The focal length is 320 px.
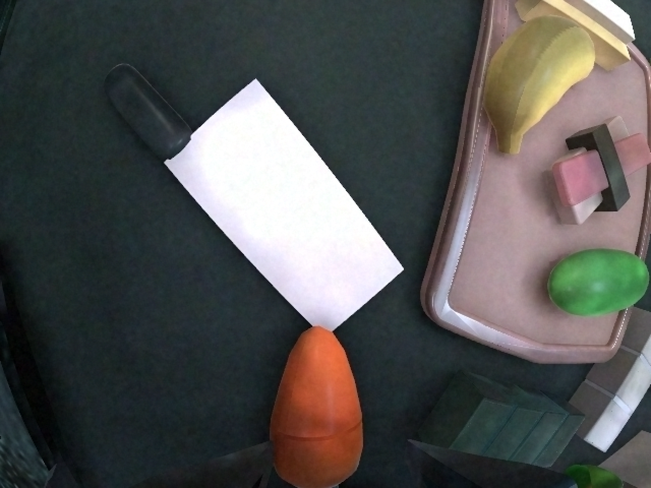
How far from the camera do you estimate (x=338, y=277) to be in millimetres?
134

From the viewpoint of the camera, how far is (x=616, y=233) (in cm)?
13.5

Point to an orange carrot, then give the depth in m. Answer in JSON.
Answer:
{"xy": [320, 436], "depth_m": 0.110}

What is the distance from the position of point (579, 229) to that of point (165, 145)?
0.672 ft

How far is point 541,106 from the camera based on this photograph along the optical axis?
0.102 meters

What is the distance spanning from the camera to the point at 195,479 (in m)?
0.063

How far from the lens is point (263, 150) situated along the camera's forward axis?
0.126 meters

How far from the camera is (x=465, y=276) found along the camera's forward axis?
13.3cm

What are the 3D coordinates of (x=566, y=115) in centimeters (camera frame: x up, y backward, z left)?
(6.9, -12.9, -12.9)

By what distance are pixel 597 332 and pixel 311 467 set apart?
0.577 ft

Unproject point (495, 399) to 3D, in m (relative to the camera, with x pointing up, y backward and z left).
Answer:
(-0.068, -0.117, -0.075)

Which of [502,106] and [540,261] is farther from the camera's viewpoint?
[540,261]

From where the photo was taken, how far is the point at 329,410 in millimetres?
112

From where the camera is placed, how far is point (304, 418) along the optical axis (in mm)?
111

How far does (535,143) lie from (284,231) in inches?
5.04

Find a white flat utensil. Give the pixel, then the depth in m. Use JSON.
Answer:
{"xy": [268, 214], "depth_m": 0.129}

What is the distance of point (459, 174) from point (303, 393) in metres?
0.110

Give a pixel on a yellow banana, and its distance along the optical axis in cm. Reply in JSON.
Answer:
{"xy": [569, 54], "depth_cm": 9.1}

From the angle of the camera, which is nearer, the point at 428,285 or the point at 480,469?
the point at 480,469

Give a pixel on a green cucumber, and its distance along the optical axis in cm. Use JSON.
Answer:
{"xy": [604, 275], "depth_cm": 10.8}
